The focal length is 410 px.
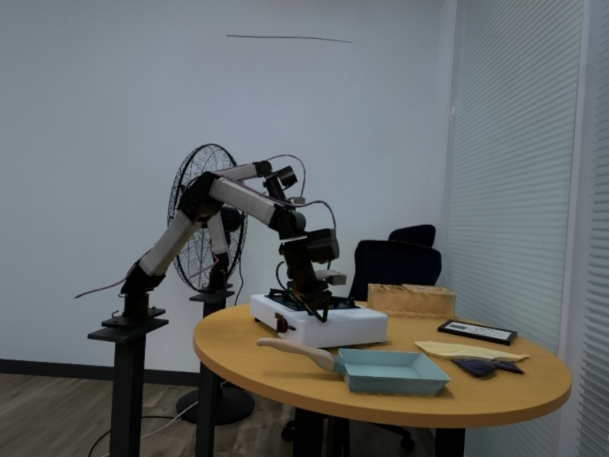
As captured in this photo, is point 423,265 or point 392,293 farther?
point 423,265

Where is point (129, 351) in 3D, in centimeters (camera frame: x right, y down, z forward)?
(-46.4, 32.7, 108.6)

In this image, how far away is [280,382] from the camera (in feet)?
2.620

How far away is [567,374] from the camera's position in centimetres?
96.7

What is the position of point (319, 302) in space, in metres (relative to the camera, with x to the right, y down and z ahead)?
(0.036, 0.172, 0.949)

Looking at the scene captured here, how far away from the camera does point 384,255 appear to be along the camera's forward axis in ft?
7.724

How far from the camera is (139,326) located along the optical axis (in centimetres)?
112.0

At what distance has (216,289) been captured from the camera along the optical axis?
5.224 feet

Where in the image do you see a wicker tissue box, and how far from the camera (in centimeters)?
[414, 301], 148.1 centimeters

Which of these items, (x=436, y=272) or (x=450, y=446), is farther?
(x=436, y=272)

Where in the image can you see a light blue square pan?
[354,371]

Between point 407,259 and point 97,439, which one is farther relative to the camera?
point 407,259

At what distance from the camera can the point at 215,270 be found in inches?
63.03

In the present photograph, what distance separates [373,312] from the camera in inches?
44.11

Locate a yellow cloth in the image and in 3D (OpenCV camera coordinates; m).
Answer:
(452, 353), at (0.366, 0.309, 1.013)

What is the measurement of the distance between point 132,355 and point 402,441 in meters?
1.429

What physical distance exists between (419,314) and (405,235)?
95.1 centimetres

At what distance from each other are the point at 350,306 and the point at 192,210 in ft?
1.737

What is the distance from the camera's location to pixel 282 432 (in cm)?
195.4

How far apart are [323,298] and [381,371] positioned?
7.95 inches

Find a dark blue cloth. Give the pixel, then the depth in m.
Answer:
(484, 370), 0.910 m
